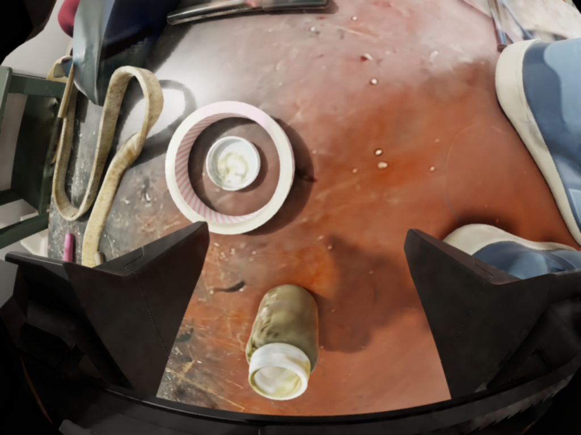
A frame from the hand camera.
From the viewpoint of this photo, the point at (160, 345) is 2.9 inches away.
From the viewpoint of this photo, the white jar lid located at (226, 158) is 7.8 inches away.
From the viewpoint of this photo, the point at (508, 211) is 7.6 inches away.
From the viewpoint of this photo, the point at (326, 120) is 7.4 inches away.
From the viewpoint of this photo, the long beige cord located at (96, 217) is 8.3 inches away.
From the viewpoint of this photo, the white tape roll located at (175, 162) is 7.1 inches away.
